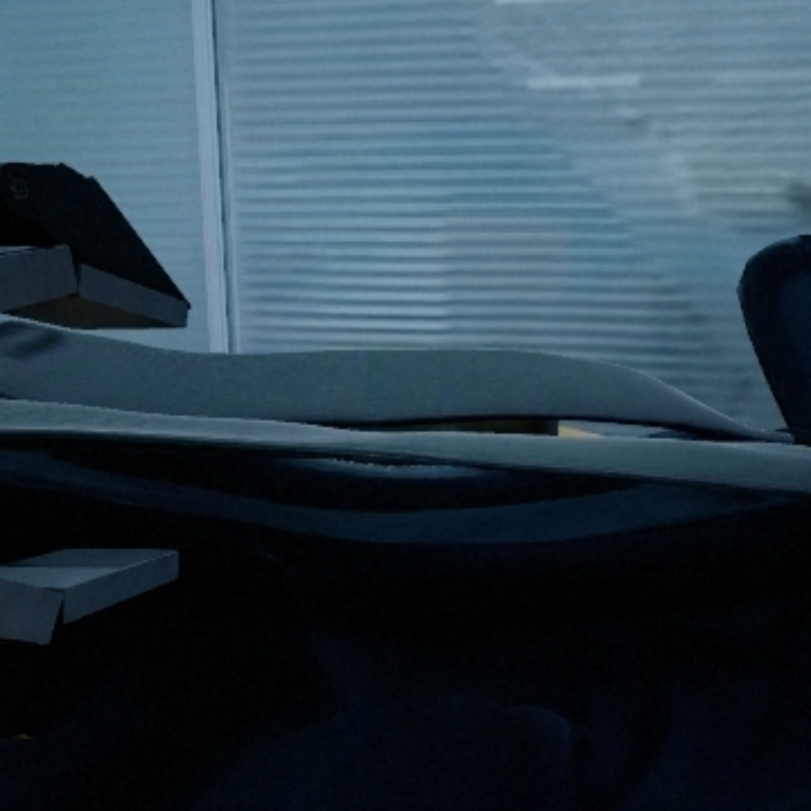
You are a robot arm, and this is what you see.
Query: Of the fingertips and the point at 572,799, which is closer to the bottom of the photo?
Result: the point at 572,799
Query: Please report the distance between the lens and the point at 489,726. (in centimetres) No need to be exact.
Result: 17
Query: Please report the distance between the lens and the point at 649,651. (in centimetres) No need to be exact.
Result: 18
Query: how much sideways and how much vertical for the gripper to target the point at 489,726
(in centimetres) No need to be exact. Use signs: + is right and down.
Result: (8, 7)
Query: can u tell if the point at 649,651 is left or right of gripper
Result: right
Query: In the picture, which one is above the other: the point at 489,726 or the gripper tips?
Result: the gripper tips
